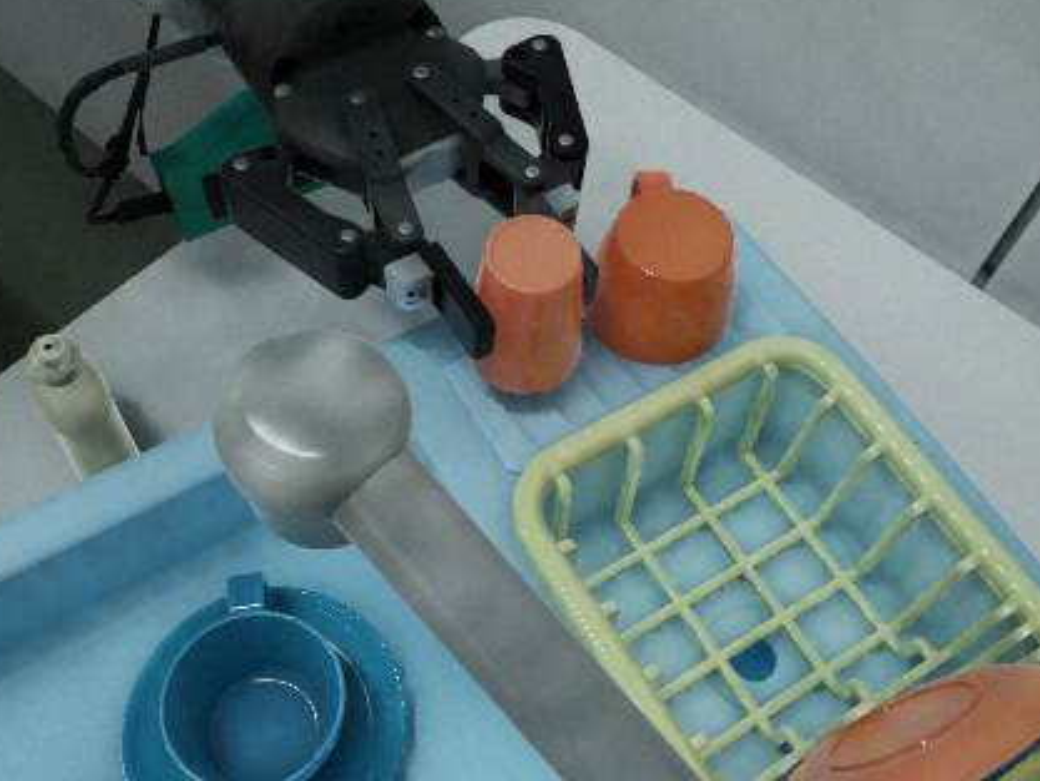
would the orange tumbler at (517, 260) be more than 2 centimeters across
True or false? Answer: True.
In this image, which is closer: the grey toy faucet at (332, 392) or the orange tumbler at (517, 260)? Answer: The grey toy faucet.
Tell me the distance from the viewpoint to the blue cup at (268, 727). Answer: 38.1 centimeters.
